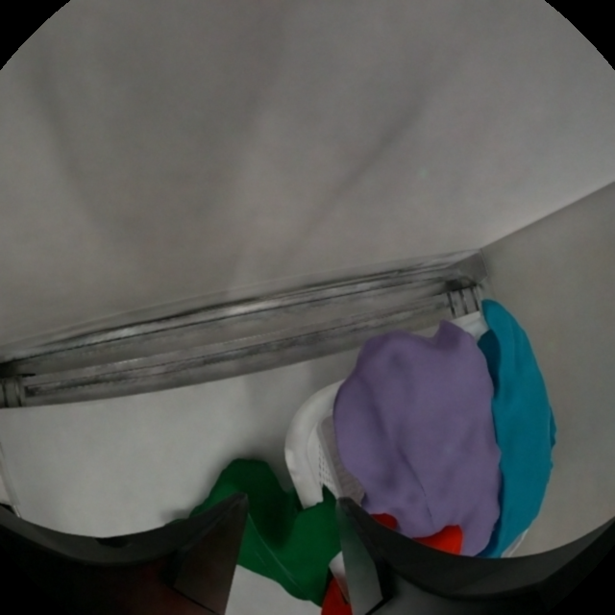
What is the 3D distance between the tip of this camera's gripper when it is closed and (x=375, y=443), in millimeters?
76

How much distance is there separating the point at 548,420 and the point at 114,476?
444 millimetres

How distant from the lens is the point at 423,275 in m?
0.374

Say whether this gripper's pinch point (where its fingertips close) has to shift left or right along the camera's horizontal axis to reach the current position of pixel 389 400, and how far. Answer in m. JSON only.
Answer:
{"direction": "right", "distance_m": 0.057}

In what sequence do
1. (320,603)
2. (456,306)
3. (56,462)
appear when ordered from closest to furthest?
(320,603)
(56,462)
(456,306)

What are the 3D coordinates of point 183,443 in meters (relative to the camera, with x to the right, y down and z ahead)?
(-0.118, 0.129, 0.213)

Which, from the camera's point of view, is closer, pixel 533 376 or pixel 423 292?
pixel 533 376

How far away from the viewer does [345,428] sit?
5.85 inches

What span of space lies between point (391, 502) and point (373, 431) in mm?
52

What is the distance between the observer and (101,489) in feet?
0.570

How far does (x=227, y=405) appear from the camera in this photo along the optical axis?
23.2cm

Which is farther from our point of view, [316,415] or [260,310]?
[260,310]

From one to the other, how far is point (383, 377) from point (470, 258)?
1.063 ft

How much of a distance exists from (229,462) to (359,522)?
0.643 ft

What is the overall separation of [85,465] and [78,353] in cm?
13.5

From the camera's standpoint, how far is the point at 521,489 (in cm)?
14.4

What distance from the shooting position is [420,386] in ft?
0.501

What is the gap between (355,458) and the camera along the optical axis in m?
0.146

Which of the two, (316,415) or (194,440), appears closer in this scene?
(316,415)

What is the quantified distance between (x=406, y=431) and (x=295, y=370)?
13.2 cm

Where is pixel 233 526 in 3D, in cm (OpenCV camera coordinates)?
(-2.8, 8.4, 7.6)

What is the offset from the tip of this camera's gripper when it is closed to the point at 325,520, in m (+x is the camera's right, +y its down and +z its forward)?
(0.019, 0.058, 0.040)

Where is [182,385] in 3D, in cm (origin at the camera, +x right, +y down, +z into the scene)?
(-12.3, 7.7, 23.5)

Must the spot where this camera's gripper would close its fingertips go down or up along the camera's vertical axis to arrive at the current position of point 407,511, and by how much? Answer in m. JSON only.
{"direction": "down", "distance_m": 0.056}

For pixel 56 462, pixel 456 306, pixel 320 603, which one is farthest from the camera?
pixel 456 306

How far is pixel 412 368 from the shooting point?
0.511 feet

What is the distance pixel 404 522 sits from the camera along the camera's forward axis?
0.460ft
